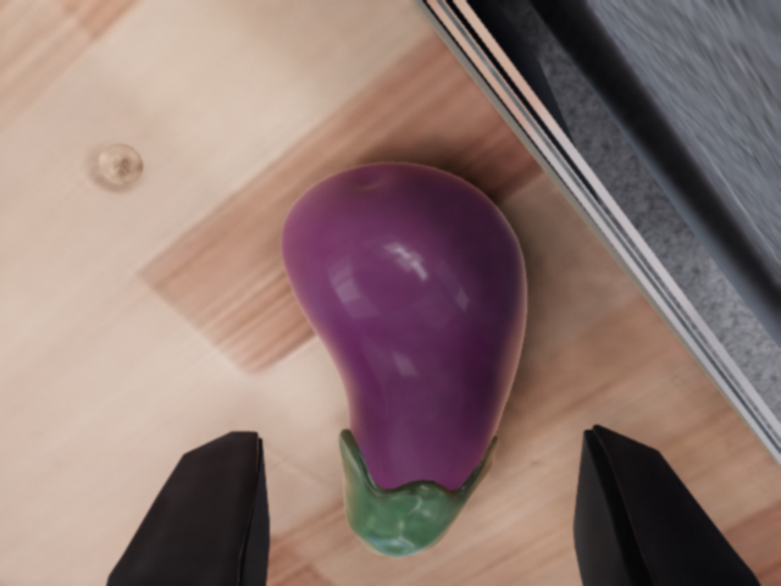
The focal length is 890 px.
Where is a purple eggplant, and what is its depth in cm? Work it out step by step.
Pixel: (419, 405)
Edge pixels: (337, 372), (525, 326)
Apparent size = √((525 − 337)² + (372 − 326)²) = 194 px
True size ≈ 3.2 cm
Depth = focal length × true size / apparent size = 890 × 3.2 / 194 = 14.7 cm
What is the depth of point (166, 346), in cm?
16.4
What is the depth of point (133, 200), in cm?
15.0
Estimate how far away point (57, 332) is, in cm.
16.2
